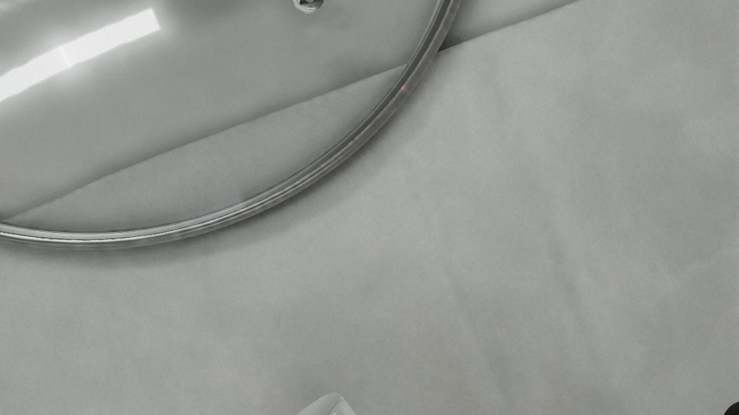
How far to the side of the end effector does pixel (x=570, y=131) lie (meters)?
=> 0.088 m to the right
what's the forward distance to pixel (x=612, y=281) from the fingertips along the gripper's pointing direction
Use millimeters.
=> 123 mm
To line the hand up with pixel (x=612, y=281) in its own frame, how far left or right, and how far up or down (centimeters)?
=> 10.1 cm to the right, 5.2 cm down
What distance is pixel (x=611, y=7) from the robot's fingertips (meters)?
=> 0.198 m
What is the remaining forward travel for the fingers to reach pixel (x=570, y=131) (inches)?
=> 5.7 in
